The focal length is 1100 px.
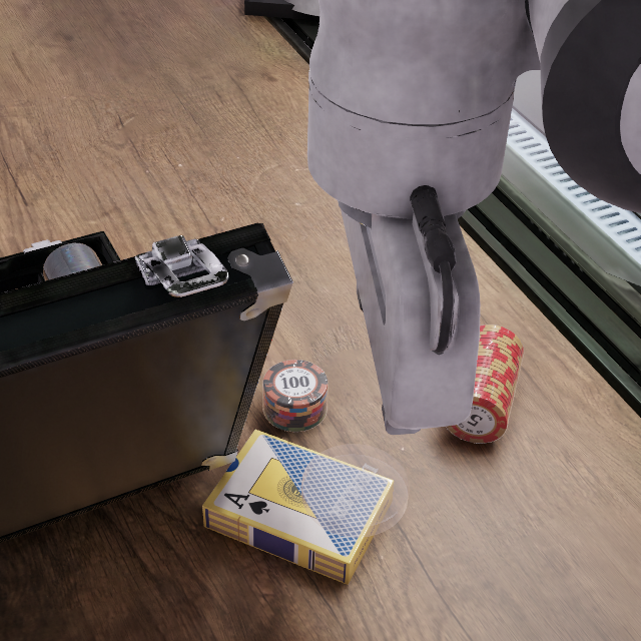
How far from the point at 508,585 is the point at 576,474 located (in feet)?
0.315

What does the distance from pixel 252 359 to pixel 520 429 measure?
24.3 centimetres

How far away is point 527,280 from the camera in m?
0.803

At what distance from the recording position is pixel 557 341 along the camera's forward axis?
2.479ft

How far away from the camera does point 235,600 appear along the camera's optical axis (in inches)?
23.37

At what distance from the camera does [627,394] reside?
72.2 cm

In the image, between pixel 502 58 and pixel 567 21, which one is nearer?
pixel 567 21

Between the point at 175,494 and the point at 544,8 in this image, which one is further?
the point at 175,494

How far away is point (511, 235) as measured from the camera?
33.22 inches

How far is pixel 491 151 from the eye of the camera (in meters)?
0.462

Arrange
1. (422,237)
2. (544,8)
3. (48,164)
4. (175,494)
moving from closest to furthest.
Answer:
(544,8), (422,237), (175,494), (48,164)

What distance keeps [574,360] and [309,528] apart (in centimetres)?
24.0

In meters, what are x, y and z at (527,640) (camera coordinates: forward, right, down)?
(0.580, 0.109, 0.169)

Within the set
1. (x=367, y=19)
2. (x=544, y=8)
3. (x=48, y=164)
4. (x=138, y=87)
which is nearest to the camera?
(x=544, y=8)

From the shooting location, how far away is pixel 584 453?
679 millimetres

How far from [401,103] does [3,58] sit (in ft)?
2.301

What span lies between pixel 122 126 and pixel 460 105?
22.26 inches

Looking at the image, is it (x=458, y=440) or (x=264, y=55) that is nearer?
(x=458, y=440)

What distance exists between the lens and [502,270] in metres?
0.812

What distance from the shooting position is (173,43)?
3.481ft

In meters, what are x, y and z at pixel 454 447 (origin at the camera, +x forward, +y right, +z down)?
(0.680, 0.083, 0.078)

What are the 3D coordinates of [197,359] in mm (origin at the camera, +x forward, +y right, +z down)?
(489, -55, 17)

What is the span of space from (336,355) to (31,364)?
1.115 ft
